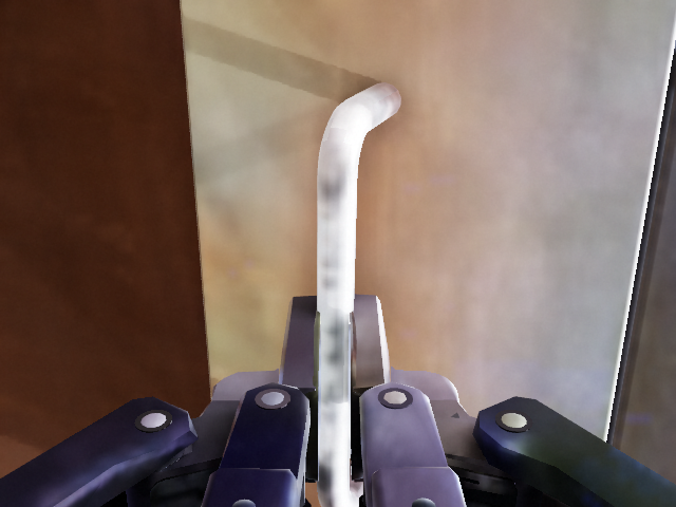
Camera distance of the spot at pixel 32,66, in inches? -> It's roughly 13in from the lens.
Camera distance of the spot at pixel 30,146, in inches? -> It's roughly 13in from the lens.
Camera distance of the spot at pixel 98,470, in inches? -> It's roughly 4in from the lens.
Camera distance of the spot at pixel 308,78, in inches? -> It's roughly 7in from the lens.
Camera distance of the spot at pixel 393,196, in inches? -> It's roughly 7in from the lens.
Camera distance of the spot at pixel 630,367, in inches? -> It's roughly 10in from the lens.
